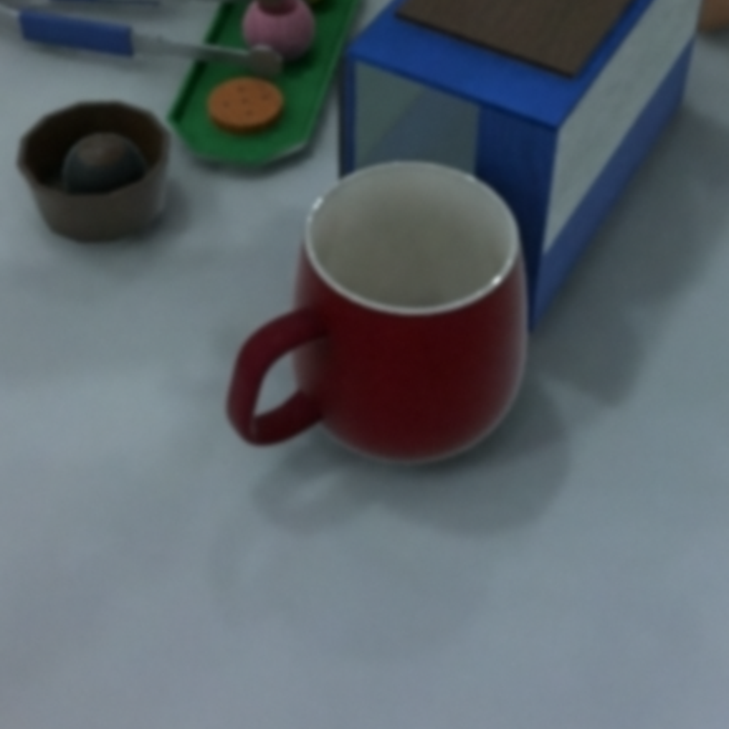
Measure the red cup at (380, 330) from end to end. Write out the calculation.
True size ~ 11.2 cm
Edges: (366, 456), (401, 162)
Size in pixels = sqrt((401 - 366)**2 + (456 - 162)**2) = 296 px
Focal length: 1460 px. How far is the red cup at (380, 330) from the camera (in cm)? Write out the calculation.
Depth = focal length * true size / size in pixels = 1460 * 11.2 / 296 = 55.2 cm
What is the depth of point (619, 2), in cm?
58.6
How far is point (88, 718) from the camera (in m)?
0.484
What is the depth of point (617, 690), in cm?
49.5
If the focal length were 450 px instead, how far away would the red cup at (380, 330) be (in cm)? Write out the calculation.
Depth = focal length * true size / size in pixels = 450 * 11.2 / 296 = 17.0 cm
